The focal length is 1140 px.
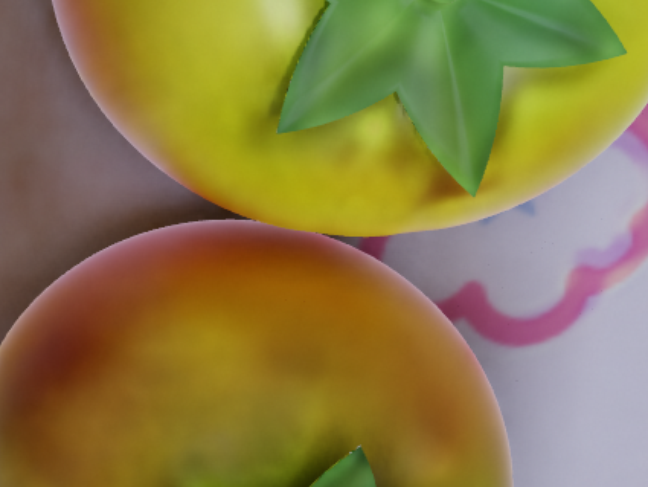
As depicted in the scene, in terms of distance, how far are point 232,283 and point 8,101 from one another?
51mm

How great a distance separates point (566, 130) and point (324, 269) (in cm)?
3.8

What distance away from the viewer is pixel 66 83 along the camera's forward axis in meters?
0.17

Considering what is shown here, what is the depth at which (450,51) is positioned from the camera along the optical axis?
0.12 m

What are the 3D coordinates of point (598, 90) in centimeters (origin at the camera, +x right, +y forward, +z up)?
(2.9, 12.2, 1.6)

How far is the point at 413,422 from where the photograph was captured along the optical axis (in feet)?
0.45

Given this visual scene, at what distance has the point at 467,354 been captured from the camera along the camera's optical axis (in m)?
0.15

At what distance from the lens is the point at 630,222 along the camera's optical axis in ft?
0.63

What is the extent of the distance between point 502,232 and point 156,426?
81 millimetres

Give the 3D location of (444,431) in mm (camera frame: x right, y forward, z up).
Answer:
(15, 140, -23)

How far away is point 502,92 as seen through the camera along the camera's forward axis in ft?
0.39

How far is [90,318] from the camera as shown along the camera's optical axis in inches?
5.42

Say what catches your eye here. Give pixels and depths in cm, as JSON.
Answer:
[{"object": "red yellow tomato", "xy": [301, 416], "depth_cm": 13.3}]

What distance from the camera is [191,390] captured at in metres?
0.13

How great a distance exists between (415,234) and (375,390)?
0.175ft
